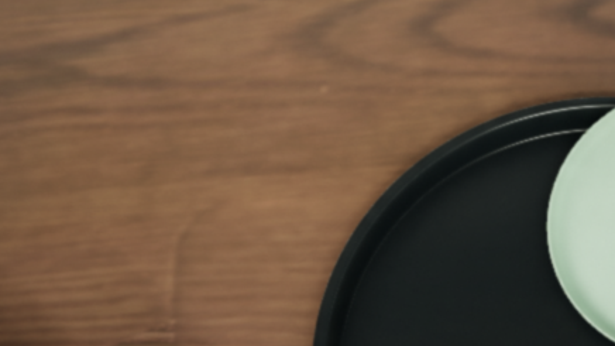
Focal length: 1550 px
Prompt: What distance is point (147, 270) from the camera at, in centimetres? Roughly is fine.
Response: around 109 centimetres

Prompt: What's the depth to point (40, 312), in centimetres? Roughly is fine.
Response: around 109 centimetres

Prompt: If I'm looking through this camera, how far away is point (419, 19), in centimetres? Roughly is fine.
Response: around 113 centimetres

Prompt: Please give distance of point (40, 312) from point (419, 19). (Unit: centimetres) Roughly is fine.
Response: around 35 centimetres

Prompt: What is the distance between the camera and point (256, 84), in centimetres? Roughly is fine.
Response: around 114 centimetres

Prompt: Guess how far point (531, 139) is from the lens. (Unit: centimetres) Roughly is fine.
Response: around 106 centimetres

